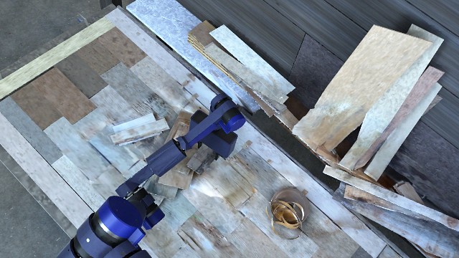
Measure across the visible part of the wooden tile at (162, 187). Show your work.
Physical size ≈ 9.2 cm
Opposite edges: (150, 182), (176, 193)
Apparent size = √((176 - 150)² + (193 - 182)²) = 28 px
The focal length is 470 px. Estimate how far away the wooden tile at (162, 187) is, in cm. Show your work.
Distance from the camera = focal length · physical size / apparent size = 470 · 9.2 / 28 = 154.4 cm
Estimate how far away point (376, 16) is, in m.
1.204
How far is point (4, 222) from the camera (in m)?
2.110
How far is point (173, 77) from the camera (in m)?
1.718
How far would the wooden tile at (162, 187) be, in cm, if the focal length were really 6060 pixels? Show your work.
Distance from the camera = focal length · physical size / apparent size = 6060 · 9.2 / 28 = 1991.1 cm
